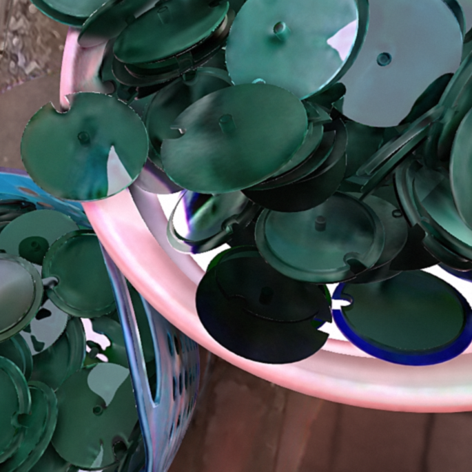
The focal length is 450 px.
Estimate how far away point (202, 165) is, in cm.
22.1
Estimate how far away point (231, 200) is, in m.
0.298
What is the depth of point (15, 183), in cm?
43.3
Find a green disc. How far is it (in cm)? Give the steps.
Location: (87, 158)
Edge pixels: (20, 147), (148, 147)
Apparent size = 148 - 20 = 128 px
Real size: about 7.7 cm
Depth = focal length * real size / apparent size = 450 * 7.7 / 128 = 27.1 cm
